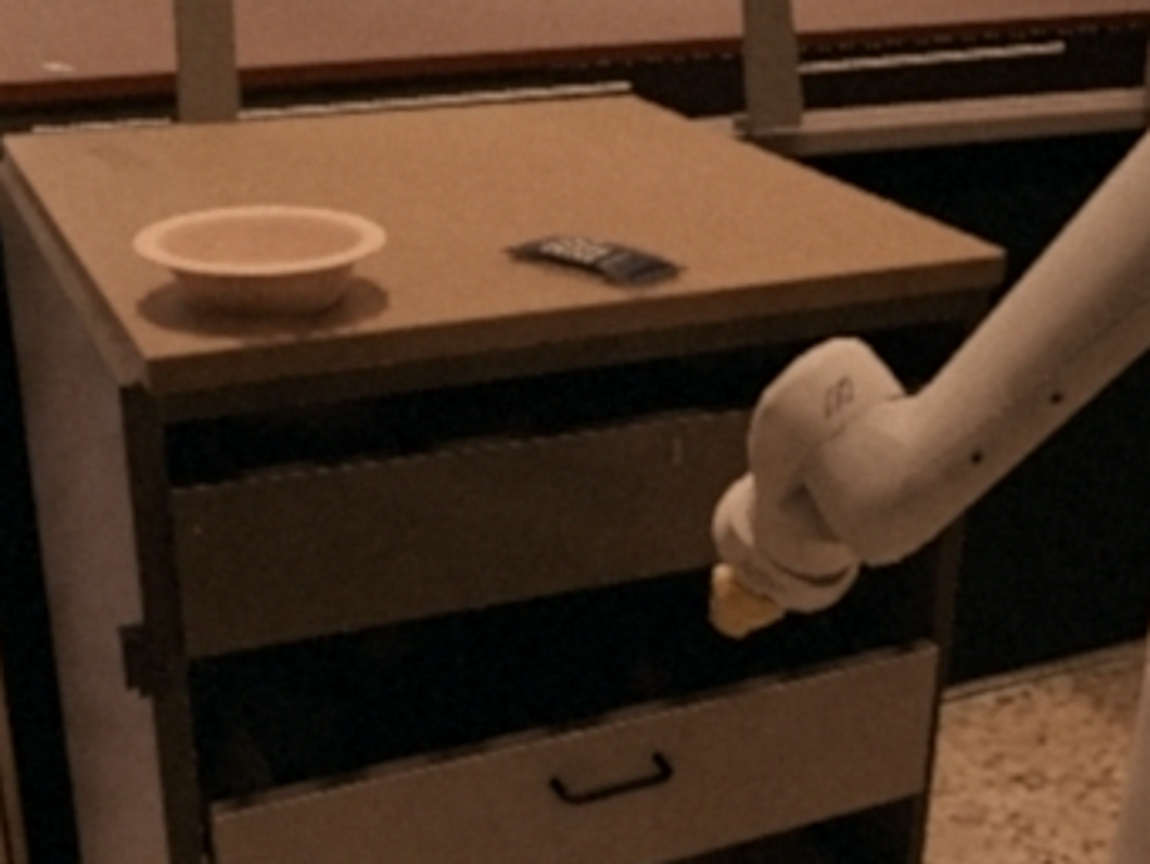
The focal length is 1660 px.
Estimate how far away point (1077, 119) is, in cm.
209.4
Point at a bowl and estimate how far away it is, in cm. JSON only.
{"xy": [247, 251], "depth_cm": 113.1}
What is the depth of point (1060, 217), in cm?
215.7
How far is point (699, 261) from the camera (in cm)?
120.4
